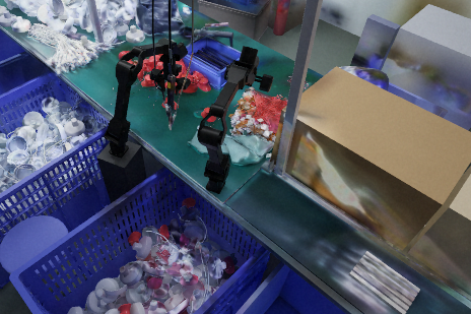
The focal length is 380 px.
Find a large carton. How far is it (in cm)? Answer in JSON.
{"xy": [354, 169], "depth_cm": 132.7}
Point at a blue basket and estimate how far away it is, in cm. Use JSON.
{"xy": [80, 212], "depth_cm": 219.5}
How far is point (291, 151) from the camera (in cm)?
151.4
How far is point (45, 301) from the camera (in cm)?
164.7
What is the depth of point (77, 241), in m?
1.57
